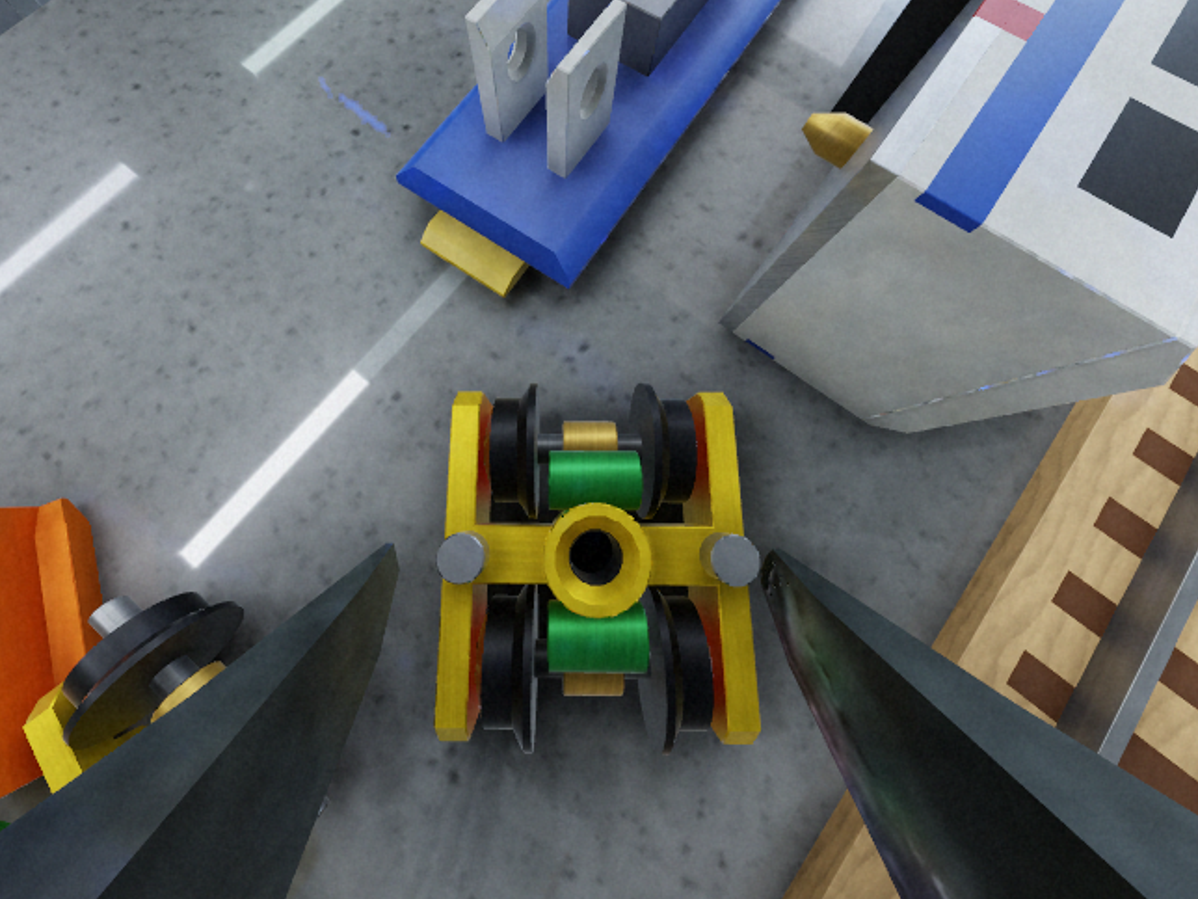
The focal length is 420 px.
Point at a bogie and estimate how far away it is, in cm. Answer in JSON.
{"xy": [691, 440], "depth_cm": 8.7}
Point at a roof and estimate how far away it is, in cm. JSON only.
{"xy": [583, 107], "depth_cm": 10.3}
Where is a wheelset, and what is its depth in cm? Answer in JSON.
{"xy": [129, 670], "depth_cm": 7.7}
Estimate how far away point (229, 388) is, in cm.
11.9
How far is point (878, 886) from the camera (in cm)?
8.6
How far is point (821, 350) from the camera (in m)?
0.103
